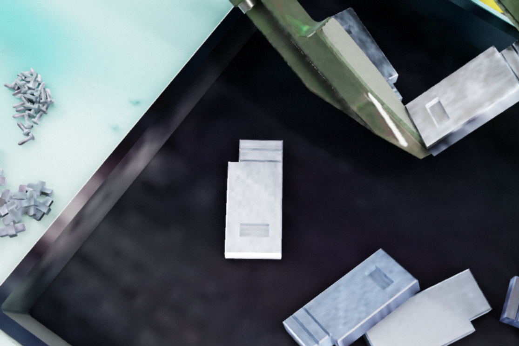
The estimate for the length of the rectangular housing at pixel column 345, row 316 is 4.2 cm.
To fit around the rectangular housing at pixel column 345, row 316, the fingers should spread 1.9 cm.
